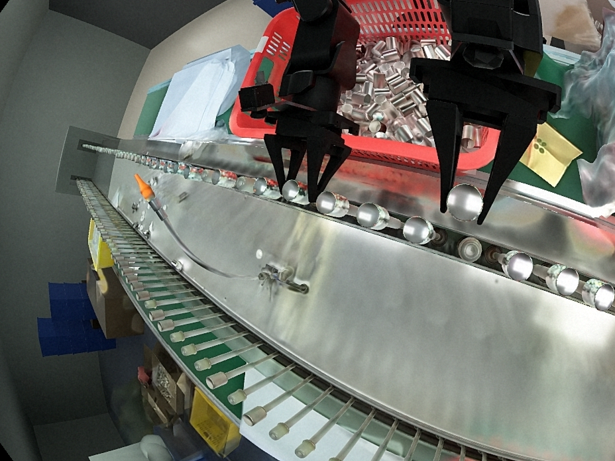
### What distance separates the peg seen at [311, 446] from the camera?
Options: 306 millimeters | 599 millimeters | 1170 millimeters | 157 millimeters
306 millimeters

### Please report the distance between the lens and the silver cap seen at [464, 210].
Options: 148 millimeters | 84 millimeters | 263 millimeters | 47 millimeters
148 millimeters

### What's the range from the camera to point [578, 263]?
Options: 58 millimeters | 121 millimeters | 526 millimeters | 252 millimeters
252 millimeters

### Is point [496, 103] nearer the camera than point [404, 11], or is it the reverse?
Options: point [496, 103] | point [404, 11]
point [496, 103]

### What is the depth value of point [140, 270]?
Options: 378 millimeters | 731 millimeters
731 millimeters

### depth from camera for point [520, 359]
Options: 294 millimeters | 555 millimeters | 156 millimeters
294 millimeters

